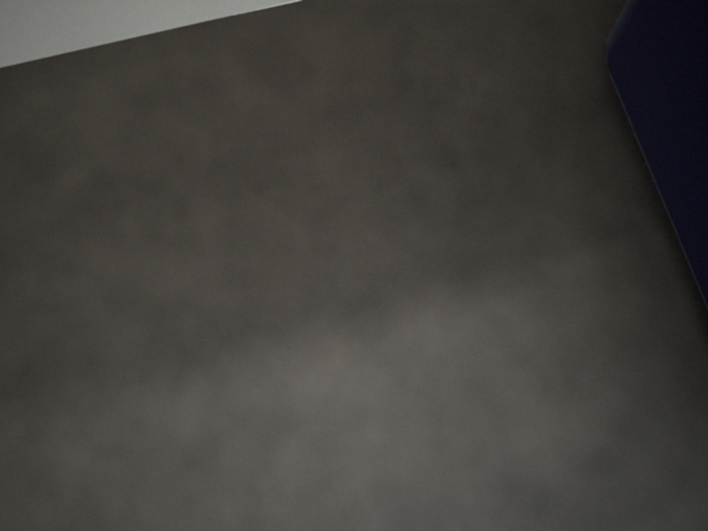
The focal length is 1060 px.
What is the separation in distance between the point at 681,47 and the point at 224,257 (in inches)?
17.61

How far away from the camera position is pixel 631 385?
3.235 ft

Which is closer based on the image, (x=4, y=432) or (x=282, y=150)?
(x=4, y=432)

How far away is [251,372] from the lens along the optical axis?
968mm

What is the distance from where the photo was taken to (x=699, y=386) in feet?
3.25

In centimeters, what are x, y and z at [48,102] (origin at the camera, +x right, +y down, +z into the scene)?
(-30.5, -16.3, 105.0)

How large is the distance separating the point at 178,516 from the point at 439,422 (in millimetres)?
247

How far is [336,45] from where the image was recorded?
1.09 m

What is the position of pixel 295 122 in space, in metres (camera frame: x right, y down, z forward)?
(-0.059, -0.143, 1.058)

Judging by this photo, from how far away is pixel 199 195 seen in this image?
1.02 meters

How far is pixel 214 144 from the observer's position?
1.04m

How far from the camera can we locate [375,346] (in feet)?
3.23

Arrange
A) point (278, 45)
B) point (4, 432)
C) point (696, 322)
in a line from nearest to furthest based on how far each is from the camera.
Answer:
point (4, 432) → point (696, 322) → point (278, 45)

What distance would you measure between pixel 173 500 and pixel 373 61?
1.574 ft

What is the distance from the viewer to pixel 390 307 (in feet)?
3.27

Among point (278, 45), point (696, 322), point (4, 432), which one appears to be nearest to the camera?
point (4, 432)

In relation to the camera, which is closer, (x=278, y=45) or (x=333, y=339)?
(x=333, y=339)

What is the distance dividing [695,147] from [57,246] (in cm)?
58.7

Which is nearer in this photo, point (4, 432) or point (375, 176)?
point (4, 432)

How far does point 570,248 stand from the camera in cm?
102.9

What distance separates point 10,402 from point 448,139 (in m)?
0.49

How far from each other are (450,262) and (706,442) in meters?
0.28

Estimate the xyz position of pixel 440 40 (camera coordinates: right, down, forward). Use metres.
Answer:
(0.089, -0.232, 1.100)
